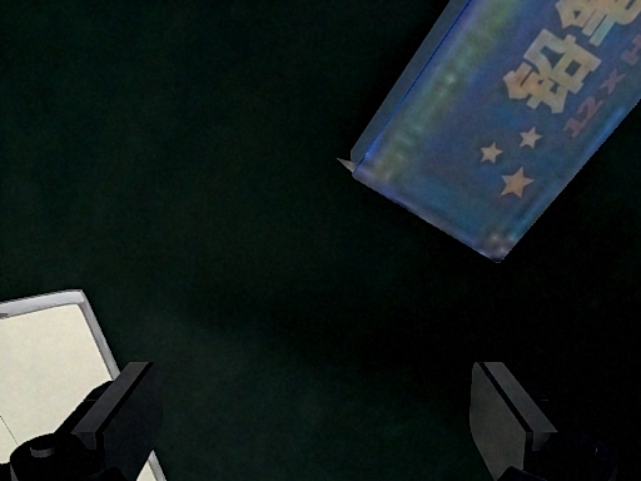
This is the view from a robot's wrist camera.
> Is the point at 485,16 nearer to the camera than the point at 629,257, or the other way round?
the point at 485,16
> Tell me which of the point at 393,130 and the point at 326,434 sits nearer to the lens.
the point at 393,130
> How far is the point at 21,396 from where the picture was taken?
21.2 centimetres
> What's the camera depth reading for the point at 272,251?
19.2 centimetres
> Find the depth of the point at 178,51.
16.6 centimetres
